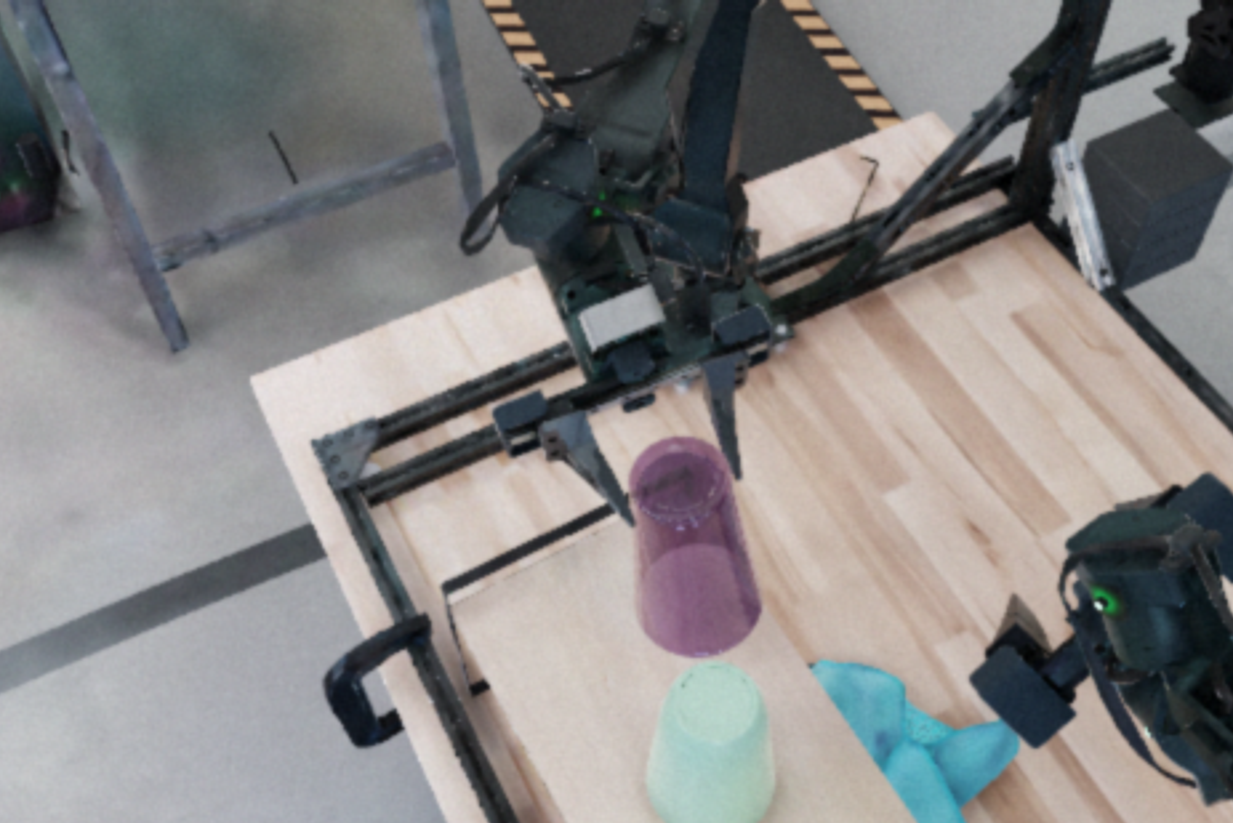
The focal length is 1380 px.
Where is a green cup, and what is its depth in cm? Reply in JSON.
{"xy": [717, 725], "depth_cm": 80.0}
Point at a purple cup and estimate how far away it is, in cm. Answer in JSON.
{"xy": [685, 589], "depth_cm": 86.6}
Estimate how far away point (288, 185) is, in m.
2.57
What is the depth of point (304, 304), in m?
2.40
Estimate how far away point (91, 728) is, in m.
1.95
